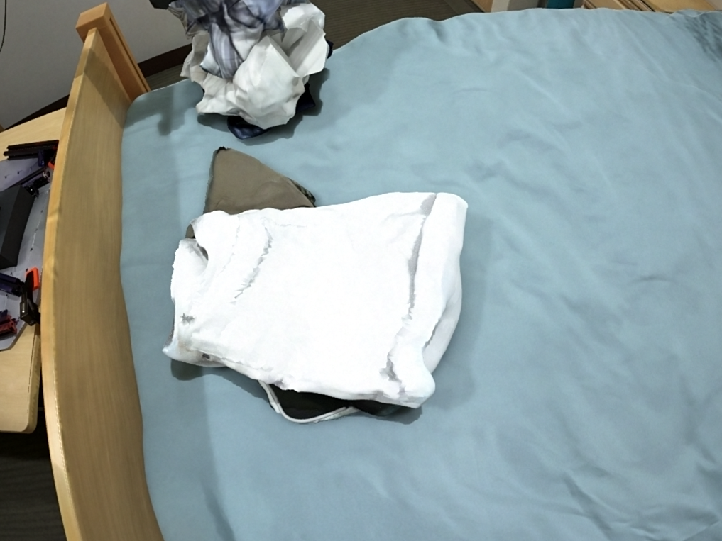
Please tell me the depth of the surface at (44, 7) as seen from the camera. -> 1328 mm
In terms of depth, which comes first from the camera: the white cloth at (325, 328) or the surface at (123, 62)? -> the white cloth at (325, 328)
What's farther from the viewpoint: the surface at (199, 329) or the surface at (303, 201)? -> the surface at (303, 201)
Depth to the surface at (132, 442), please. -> 429 mm
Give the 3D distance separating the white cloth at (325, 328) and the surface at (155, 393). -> 250 mm
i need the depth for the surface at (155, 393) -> 483 mm
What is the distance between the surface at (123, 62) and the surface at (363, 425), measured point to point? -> 776 mm
